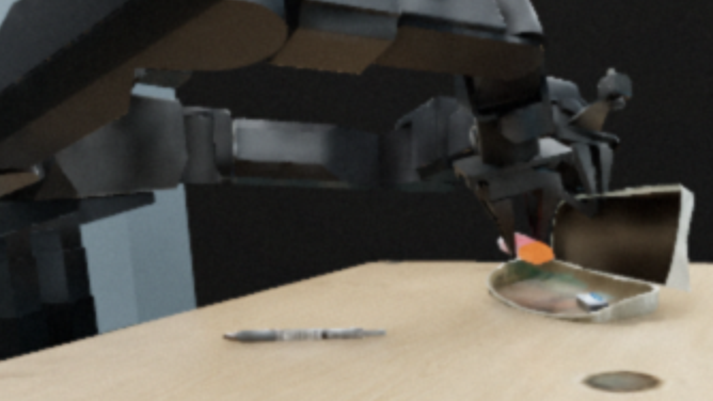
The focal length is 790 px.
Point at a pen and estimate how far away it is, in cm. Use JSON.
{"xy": [312, 333], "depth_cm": 68.4}
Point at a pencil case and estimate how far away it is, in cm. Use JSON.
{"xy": [609, 244], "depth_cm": 81.6}
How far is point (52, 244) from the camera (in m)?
0.996
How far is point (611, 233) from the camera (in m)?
0.810
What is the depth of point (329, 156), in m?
1.148
